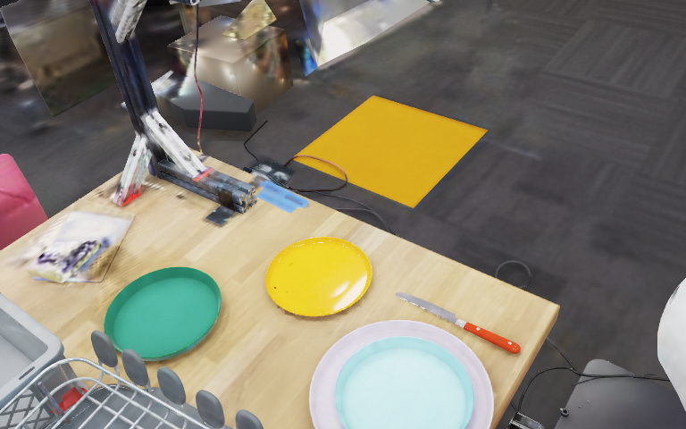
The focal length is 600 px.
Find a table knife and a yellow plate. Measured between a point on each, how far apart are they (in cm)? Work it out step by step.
Table knife: pixel (504, 342), depth ≈ 85.9 cm
Yellow plate: pixel (305, 282), depth ≈ 98.4 cm
Gap across the image ≈ 30.2 cm
Depth gap = 98.4 - 85.9 = 12.5 cm
Total distance = sqrt(gap across the image^2 + depth gap^2) = sqrt(30.2^2 + 12.5^2) = 32.7 cm
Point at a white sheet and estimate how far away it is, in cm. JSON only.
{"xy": [79, 227], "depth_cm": 113.5}
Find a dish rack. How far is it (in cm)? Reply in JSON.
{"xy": [120, 415], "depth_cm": 77.5}
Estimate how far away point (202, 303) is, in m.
0.97
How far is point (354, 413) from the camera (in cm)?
79.9
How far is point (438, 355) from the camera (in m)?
0.85
